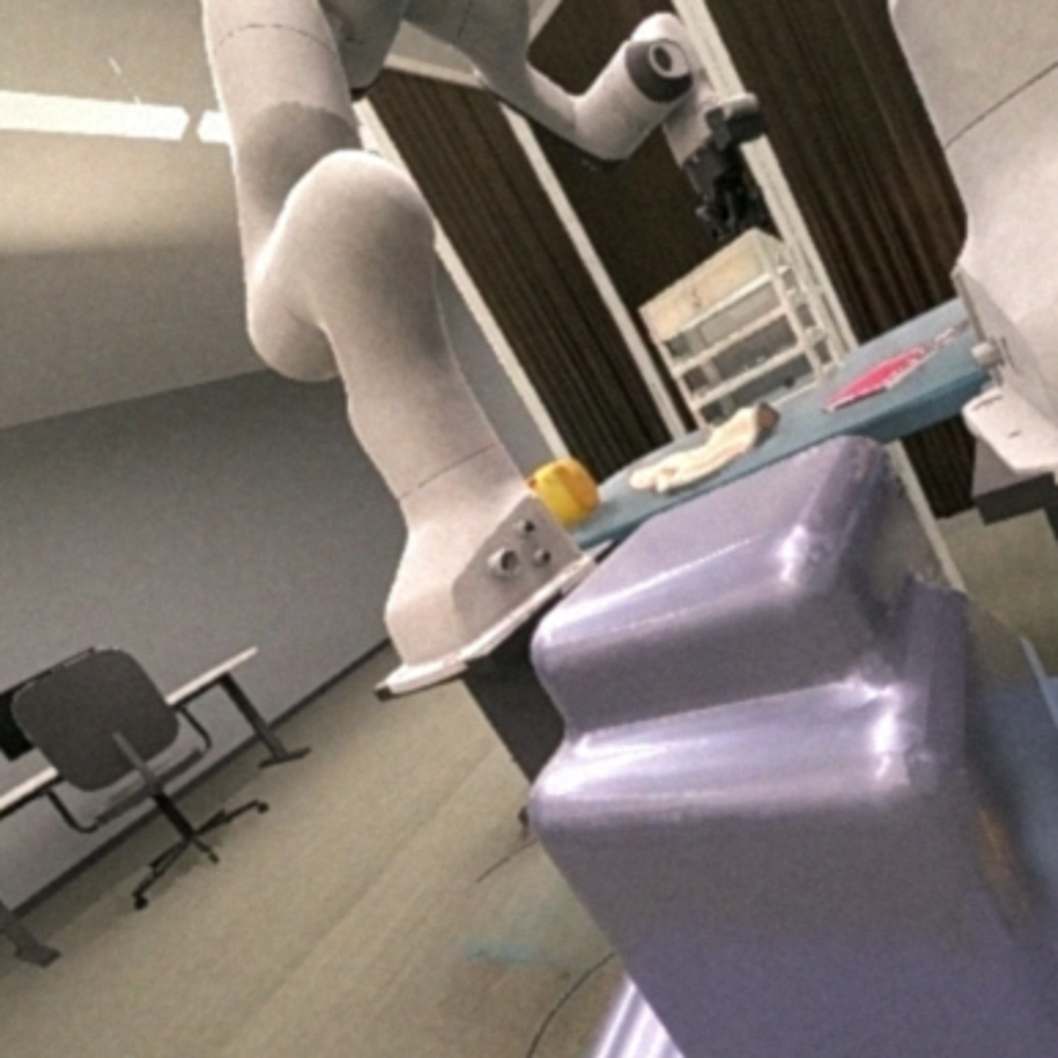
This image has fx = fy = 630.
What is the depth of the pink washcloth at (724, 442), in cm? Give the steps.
Real size ~ 20.4 cm
Edges: (641, 490), (778, 412)
Size in the image = sqrt((778 - 641)**2 + (490 - 412)**2) = 158 px
Distance from the camera = focal length * real size / size in the image = 630 * 20.4 / 158 = 81.3 cm
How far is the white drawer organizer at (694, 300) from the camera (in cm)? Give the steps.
Real size ~ 25.2 cm
Edges: (668, 368), (814, 296)
Size in the image = sqrt((814 - 668)**2 + (368 - 296)**2) = 163 px
Distance from the camera = focal length * real size / size in the image = 630 * 25.2 / 163 = 97.4 cm
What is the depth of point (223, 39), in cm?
52.4
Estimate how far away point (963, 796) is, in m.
0.242
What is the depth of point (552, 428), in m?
1.392
